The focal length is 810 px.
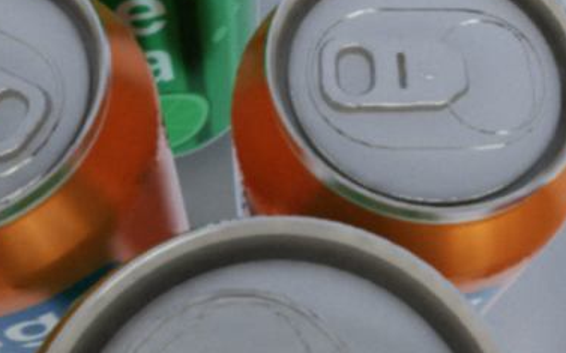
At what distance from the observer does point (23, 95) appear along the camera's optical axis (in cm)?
13.1

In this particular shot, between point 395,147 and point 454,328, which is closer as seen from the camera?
point 454,328

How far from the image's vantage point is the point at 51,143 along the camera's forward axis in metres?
0.128

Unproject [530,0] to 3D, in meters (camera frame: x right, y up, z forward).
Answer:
(0.044, 0.031, 0.141)

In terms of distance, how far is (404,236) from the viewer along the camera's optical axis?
12.6 centimetres

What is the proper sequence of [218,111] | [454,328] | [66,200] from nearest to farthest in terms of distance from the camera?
[454,328]
[66,200]
[218,111]

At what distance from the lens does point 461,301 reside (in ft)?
0.292

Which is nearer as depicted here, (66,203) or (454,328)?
(454,328)

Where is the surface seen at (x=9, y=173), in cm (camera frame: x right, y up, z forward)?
(-4.2, 0.0, 12.6)

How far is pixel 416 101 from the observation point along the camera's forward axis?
0.429ft

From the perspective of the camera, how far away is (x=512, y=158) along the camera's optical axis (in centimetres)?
12.9

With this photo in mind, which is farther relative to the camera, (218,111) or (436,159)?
(218,111)

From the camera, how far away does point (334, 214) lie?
5.03 inches

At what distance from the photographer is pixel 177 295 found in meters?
0.093

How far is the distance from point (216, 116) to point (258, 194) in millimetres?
98

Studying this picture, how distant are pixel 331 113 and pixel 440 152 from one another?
19mm

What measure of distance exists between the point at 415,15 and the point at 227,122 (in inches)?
4.27

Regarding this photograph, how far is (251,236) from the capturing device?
0.307 ft

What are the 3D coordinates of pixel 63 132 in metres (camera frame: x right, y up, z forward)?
(-0.034, 0.007, 0.129)

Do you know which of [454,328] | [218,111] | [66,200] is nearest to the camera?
[454,328]

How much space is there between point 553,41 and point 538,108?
1.5cm

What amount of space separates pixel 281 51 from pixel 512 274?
56 millimetres

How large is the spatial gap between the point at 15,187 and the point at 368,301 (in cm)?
6.1
